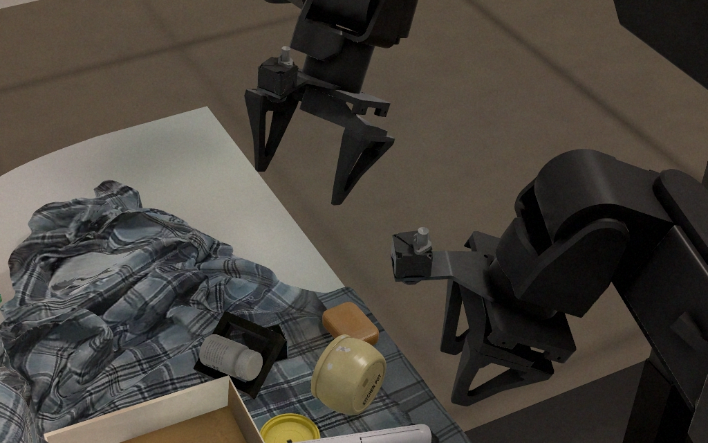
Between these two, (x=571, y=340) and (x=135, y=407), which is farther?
(x=135, y=407)

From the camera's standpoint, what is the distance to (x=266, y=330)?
3.604ft

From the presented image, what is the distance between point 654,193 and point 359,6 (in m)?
0.335

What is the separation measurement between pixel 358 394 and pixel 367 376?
0.020 m

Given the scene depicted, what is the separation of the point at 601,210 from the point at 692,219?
59 millimetres

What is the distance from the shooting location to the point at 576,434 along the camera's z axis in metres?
1.686

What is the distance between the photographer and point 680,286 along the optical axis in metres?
0.670

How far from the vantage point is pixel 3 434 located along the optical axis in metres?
0.773

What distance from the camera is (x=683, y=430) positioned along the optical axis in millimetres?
1391

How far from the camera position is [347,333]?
1.138 m

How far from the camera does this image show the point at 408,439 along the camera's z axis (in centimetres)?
100.7

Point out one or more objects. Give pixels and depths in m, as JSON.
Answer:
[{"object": "white pill bottle", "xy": [225, 358], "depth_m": 1.064}, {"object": "pale yellow round pot", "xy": [344, 392], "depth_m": 1.033}]

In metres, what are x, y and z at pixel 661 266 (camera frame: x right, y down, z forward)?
(0.198, 0.029, 0.685)

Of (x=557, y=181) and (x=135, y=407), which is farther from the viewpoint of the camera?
(x=135, y=407)

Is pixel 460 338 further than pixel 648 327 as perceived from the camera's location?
Yes

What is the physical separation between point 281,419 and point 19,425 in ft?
1.071

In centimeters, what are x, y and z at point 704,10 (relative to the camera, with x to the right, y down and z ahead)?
(29.4, -17.7, 89.2)

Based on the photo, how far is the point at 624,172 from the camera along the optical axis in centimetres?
71.2
